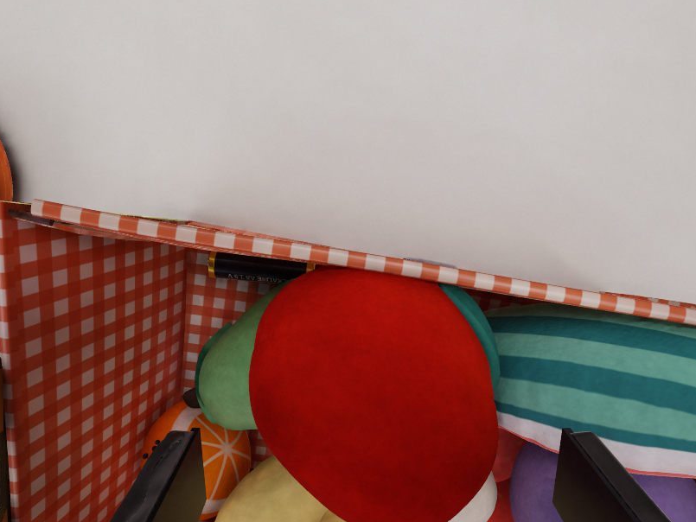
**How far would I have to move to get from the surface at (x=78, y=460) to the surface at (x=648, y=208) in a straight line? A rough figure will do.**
~28 cm

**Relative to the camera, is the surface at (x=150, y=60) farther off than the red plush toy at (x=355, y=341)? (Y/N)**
Y

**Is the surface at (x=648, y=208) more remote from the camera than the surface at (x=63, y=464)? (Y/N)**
Y

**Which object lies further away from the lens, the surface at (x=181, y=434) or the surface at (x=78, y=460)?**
the surface at (x=78, y=460)

